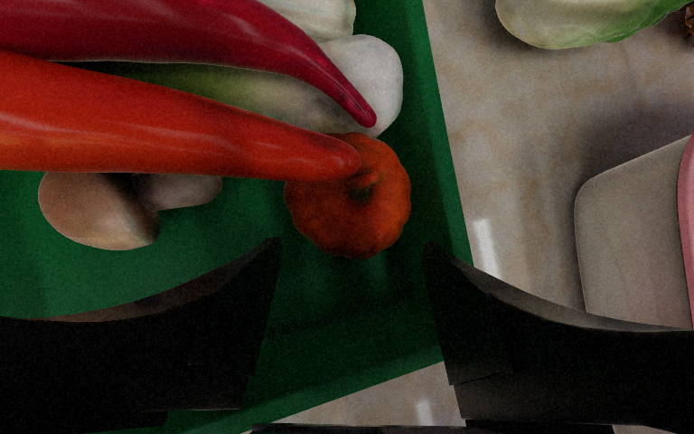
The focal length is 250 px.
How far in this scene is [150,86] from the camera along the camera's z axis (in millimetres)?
91

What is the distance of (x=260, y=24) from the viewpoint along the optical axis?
0.097m

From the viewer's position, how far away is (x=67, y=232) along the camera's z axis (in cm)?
10.6

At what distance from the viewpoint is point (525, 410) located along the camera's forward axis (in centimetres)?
6.8

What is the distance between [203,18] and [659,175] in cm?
28.0

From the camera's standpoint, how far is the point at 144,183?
121 mm

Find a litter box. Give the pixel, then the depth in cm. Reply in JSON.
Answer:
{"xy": [618, 284], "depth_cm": 19.9}

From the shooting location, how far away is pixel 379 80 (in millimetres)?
131

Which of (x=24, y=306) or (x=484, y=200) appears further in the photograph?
(x=484, y=200)

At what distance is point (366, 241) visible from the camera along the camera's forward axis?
13.8cm

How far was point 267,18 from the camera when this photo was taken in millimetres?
98

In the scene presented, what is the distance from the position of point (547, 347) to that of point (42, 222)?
0.248m

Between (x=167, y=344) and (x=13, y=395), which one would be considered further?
(x=167, y=344)

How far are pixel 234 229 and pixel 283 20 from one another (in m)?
0.124

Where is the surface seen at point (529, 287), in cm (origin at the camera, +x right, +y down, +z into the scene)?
(16.4, 6.4, 22.6)

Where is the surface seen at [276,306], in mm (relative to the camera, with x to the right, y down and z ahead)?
(-49, 63, 176)

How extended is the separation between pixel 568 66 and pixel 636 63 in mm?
92

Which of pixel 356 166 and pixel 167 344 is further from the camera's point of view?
pixel 356 166

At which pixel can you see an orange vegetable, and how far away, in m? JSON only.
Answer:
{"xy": [223, 142], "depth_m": 0.095}
